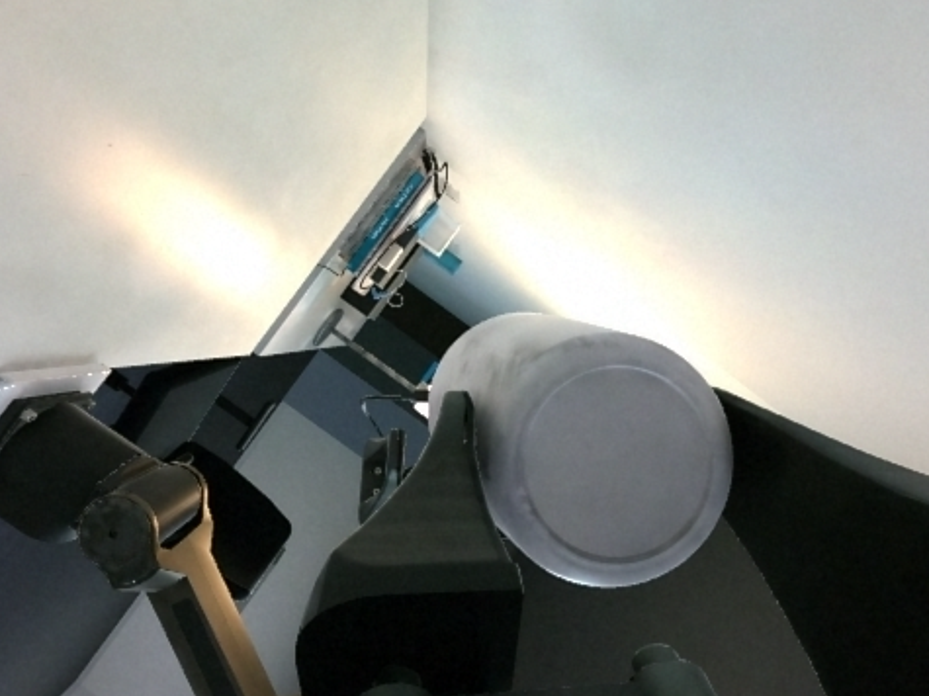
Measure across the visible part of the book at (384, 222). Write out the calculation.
Physical size ≈ 26.6 cm
Edge pixels: (350, 269), (421, 174)
Size in the image = √((421 - 350)² + (269 - 174)²) = 119 px
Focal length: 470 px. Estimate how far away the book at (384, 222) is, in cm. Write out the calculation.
Distance = focal length · physical size / size in the image = 470 · 26.6 / 119 = 105.1 cm
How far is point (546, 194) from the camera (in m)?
0.923
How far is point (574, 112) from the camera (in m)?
0.640
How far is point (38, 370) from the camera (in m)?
0.408
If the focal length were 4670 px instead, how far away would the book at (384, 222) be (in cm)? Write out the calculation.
Distance = focal length · physical size / size in the image = 4670 · 26.6 / 119 = 1043.9 cm
